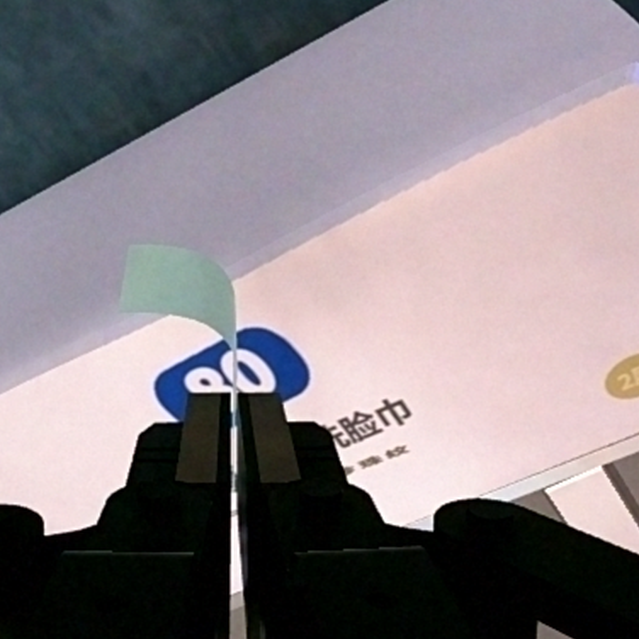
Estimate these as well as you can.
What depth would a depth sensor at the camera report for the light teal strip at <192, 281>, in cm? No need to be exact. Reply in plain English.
The camera is separated from the light teal strip at <192, 281> by 14 centimetres.
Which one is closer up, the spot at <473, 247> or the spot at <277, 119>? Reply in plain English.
Between the spot at <473, 247> and the spot at <277, 119>, the one more in the foreground is the spot at <473, 247>.
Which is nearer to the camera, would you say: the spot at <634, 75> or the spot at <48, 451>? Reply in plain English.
Of the two, the spot at <634, 75> and the spot at <48, 451>, the one nearest the camera is the spot at <634, 75>.
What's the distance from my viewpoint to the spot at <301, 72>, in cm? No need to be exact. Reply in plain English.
The spot at <301, 72> lies at roughly 26 centimetres from the camera.
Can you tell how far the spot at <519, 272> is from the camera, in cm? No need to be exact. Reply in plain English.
Relative to the camera, the spot at <519, 272> sits at a depth of 21 centimetres.
